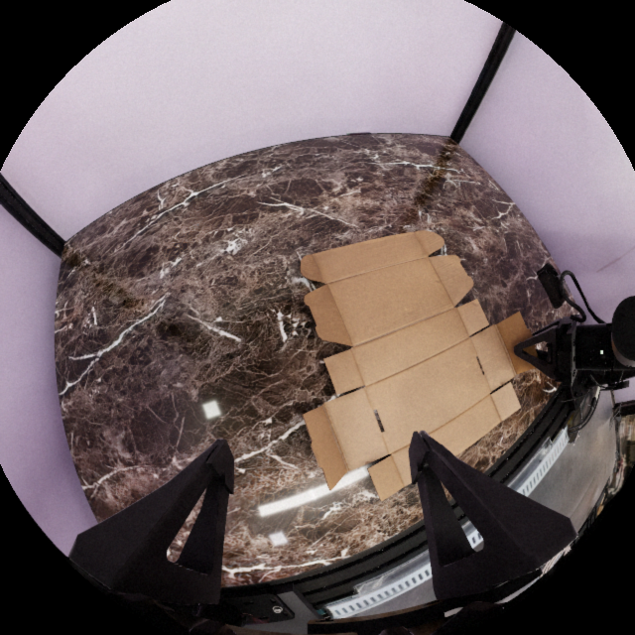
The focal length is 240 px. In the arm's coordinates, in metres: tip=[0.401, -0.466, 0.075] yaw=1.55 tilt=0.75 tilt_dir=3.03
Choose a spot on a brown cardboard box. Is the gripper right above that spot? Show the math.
Brown cardboard box: pixel (392, 316)
Spot straight below the gripper: (308, 420)
Offset right in the picture: about 0.115 m
Offset up in the picture: about 0.120 m
Picture right, in the arm's axes = (cos(yaw), sin(yaw)) = (cos(1.55), sin(1.55)) = (0.021, 1.000)
Picture up, in the arm's axes = (-sin(yaw), cos(yaw)) = (-1.000, 0.021)
Move = offset right * picture right + offset up * picture up = 0.115 * (0.021, 1.000) + 0.120 * (-1.000, 0.021) = (-0.118, 0.118) m
New position = tip + move = (0.401, -0.466) + (-0.118, 0.118) = (0.283, -0.348) m
Distance to move = sqrt((-0.118)^2 + 0.118^2) = 0.167 m
Lined up (within 0.02 m)? 0.167 >= 0.02, so no
